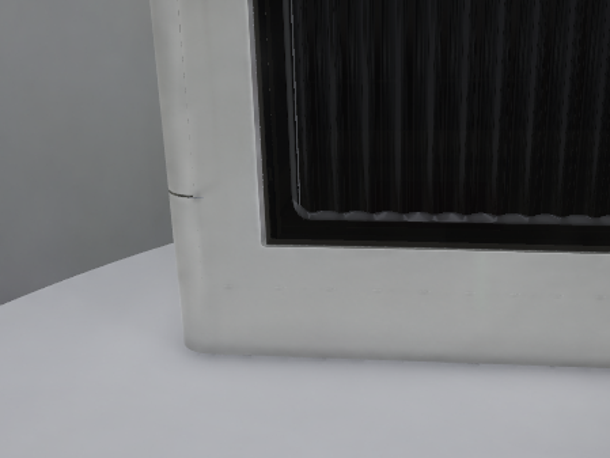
What's the depth of the surface at (135, 449) in this frame?
Around 25.3 cm
Let me check the distance from the surface at (241, 306) to the surface at (102, 249).
Around 38.9 cm
need distance the surface at (287, 328) to the surface at (246, 76)
Around 9.7 cm
Estimate the camera's range to the surface at (223, 411).
Around 27.1 cm
What's the camera depth reading for the surface at (102, 249)?
Around 66.1 cm
Depth check: which is nearer the camera, the surface at (409, 455) or the surface at (287, 328)?
The surface at (409, 455)
I'm wondering how far the surface at (135, 449) is from the surface at (223, 411).
Around 3.3 cm
